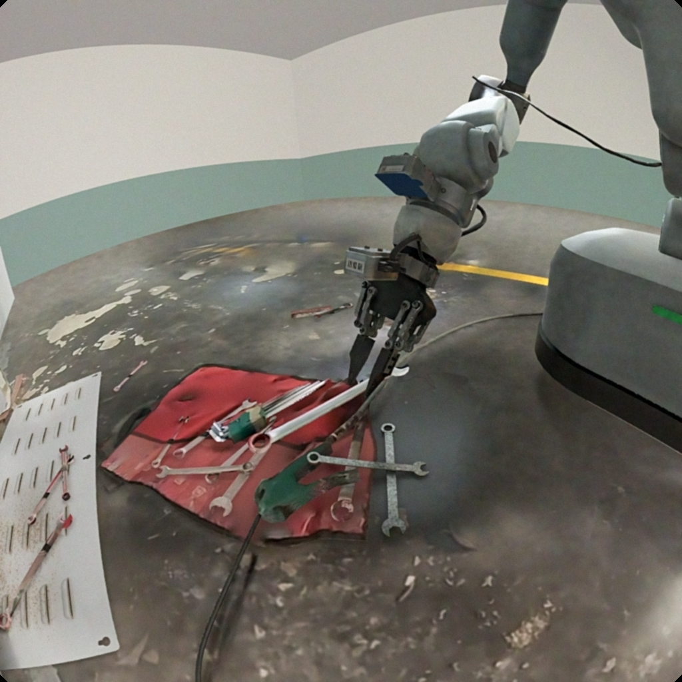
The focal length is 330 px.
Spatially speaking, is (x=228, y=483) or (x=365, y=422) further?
(x=365, y=422)

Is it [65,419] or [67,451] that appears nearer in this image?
[67,451]

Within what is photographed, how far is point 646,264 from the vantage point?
281 millimetres

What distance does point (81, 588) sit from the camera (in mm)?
216

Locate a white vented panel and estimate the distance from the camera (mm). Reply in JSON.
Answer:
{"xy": [75, 564], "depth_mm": 242}

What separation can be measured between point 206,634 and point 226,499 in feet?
0.584

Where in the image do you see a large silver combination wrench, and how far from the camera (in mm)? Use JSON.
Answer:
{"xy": [359, 387], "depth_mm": 380}

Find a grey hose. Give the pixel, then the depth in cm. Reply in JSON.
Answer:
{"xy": [417, 348], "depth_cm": 63.9}

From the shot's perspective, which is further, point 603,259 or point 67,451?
point 67,451

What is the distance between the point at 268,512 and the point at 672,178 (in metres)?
0.623

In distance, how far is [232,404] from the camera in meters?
0.538

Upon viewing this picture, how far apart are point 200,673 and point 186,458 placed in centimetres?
31.0

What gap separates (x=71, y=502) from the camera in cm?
32.7

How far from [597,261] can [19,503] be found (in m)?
0.937

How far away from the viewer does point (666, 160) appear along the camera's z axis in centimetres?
20.6

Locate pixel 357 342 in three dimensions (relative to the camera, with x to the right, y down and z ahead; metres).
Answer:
(0.020, 0.002, 0.379)

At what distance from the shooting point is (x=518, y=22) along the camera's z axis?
0.284 meters

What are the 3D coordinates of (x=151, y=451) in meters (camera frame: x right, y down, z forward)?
(-0.295, 0.173, 0.434)

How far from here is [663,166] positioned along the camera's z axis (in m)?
0.217

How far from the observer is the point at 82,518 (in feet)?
1.006
